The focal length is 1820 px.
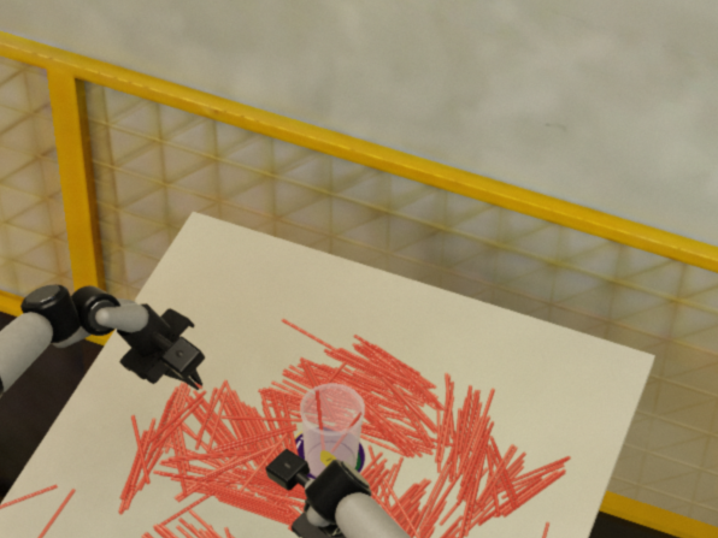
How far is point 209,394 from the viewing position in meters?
2.769

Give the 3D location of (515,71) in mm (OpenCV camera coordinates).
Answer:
(251, -318, 2913)

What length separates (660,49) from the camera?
9.081ft

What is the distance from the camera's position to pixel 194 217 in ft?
9.915

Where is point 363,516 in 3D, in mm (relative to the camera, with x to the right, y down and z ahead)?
(5, 291, 2131)

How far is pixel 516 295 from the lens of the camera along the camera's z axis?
327.8 centimetres

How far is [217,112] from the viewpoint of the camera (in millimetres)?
3203

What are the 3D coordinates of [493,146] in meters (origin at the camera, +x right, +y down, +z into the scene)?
(0.226, -0.207, 3.045)

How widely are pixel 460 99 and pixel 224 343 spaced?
570 mm

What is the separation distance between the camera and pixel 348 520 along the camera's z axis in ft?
7.021

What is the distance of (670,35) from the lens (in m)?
2.742

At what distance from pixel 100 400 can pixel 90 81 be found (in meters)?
0.748

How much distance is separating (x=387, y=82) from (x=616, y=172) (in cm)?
41.1

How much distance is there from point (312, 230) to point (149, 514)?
88.9cm

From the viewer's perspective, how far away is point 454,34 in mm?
2908

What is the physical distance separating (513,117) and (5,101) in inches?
40.59

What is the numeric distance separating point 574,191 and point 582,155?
0.086 m

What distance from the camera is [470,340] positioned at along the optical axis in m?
2.858
